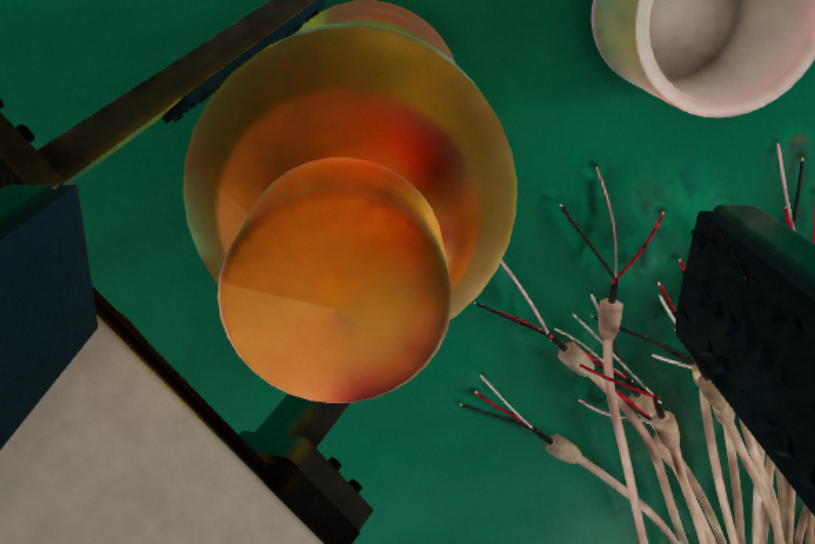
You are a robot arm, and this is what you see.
is the white cup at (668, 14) left of the jaws
Nope
In order to align with pixel (466, 159), should the arm translate left or right?
Right
gripper axis vs pixel (297, 136): inside 0.03 meters?
Yep
In the camera on the hand, the white cup is how much up or down from the gripper center line?
0.018 meters up
